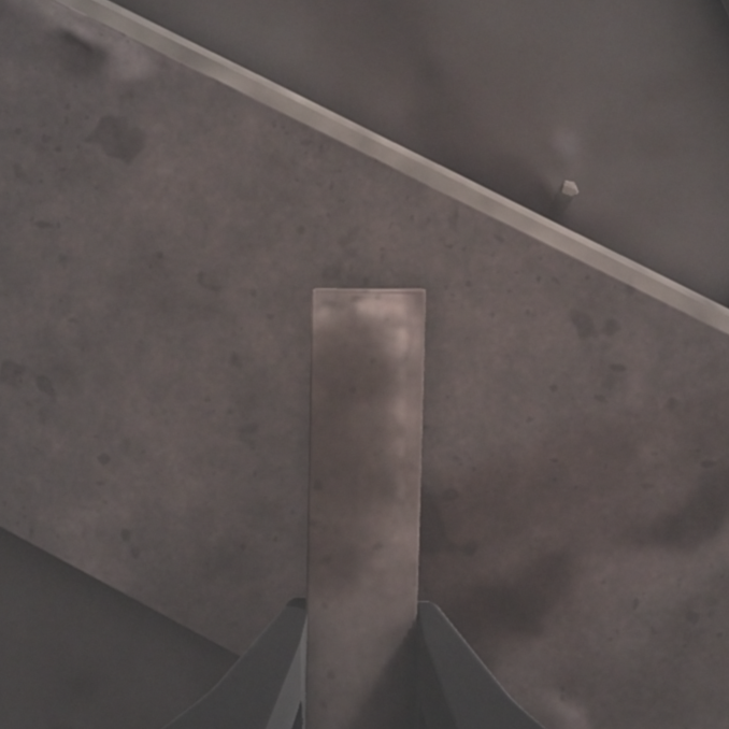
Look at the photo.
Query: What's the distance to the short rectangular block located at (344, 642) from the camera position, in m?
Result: About 0.102 m.
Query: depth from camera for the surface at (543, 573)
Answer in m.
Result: About 0.139 m.
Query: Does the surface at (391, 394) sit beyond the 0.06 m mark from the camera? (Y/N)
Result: Y.
